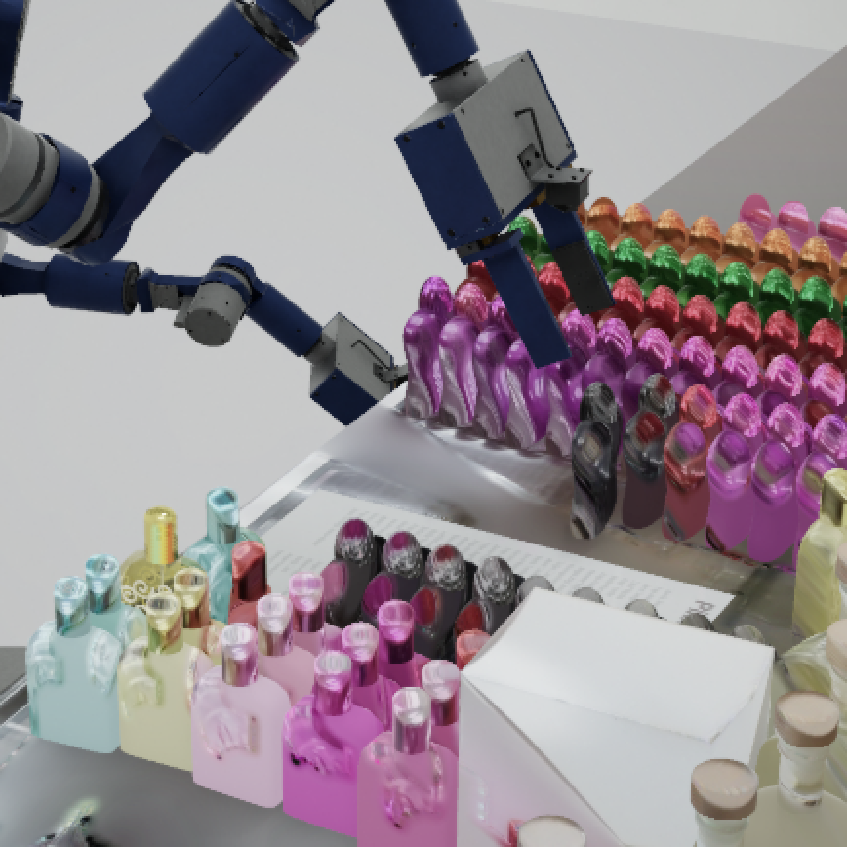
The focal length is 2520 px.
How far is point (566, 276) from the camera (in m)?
1.75
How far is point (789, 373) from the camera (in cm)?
183.4
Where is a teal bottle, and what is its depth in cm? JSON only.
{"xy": [59, 656], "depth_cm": 155.5}
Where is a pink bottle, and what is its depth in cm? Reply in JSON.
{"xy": [225, 723], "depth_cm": 150.5}
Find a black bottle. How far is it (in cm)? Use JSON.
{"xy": [594, 438], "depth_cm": 178.5}
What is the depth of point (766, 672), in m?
1.38
